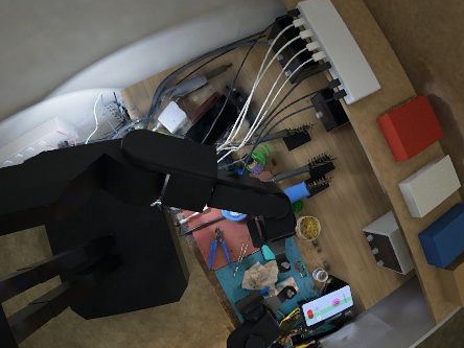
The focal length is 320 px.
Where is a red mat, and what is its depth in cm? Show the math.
Location: (207, 234)
Opposite edges: (223, 219), (234, 261)
Apparent size = √((234 - 223)² + (261 - 219)²) = 43 px
Actual size ≈ 11.7 cm
Depth = focal length · actual size / apparent size = 320 · 11.7 / 43 = 87.1 cm
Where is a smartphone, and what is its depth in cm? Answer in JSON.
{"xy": [330, 300], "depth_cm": 79.2}
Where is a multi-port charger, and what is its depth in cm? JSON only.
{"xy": [318, 27], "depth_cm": 61.3}
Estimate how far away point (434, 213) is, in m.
0.627
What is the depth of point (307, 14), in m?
0.615
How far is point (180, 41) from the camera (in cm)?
74.6
